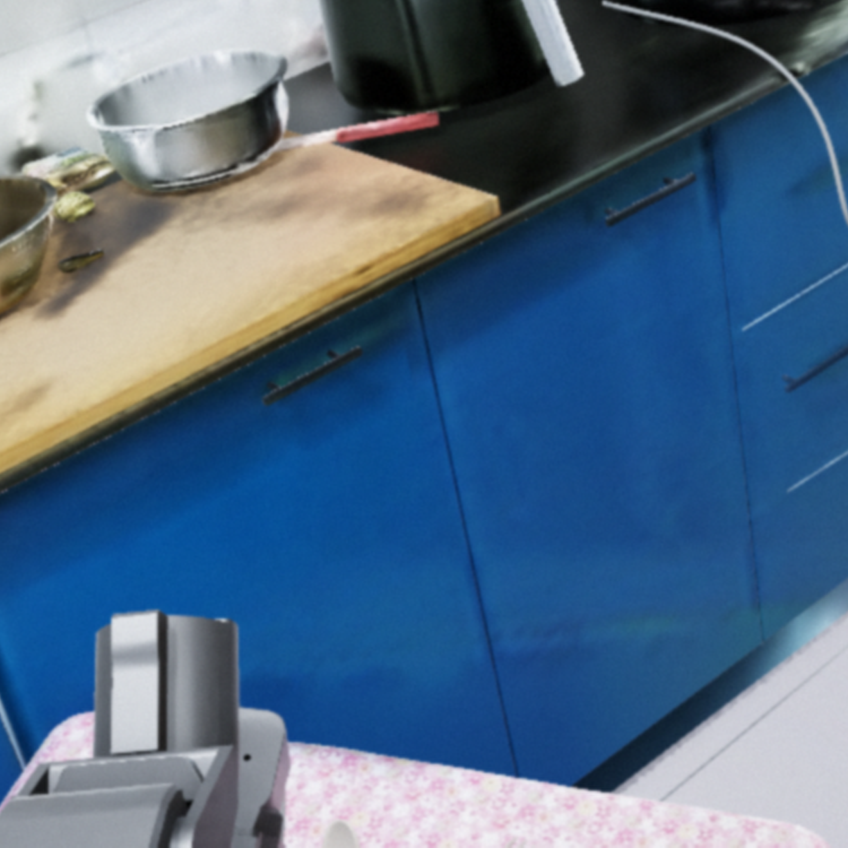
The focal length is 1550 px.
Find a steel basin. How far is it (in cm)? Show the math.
Pixel: (149, 147)
Endpoints: (104, 152), (288, 90)
Size in pixels = √((288 − 104)² + (152 − 90)²) = 194 px
Real size ≈ 19.7 cm
Distance from the camera = focal length × real size / size in pixels = 1550 × 19.7 / 194 = 157.4 cm
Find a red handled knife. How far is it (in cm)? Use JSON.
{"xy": [363, 133], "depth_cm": 162.6}
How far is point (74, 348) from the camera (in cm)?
131.3
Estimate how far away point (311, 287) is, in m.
1.32
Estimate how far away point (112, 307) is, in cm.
137.0
